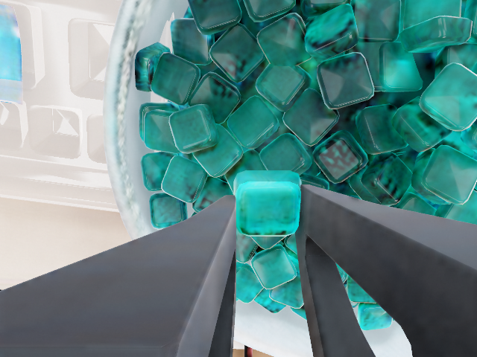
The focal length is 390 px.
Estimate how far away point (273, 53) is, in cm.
13.5
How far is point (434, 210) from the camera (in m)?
0.143
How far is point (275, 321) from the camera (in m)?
0.206
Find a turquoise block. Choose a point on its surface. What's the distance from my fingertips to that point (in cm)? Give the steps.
Where the fingertips would meet: pixel (265, 212), depth ≈ 10.0 cm
Turquoise block: pixel (272, 202), depth ≈ 9.1 cm
Forward = object depth - fingertip depth = 9.1 - 10.0 = -0.9 cm
Right of the fingertips ≈ 0.1 cm
Down from the fingertips ≈ -0.3 cm
Straight-line distance = sqrt(forward^2 + right^2 + down^2) = sqrt((-0.9)^2 + 0.1^2 + (-0.3)^2) = 1.0 cm
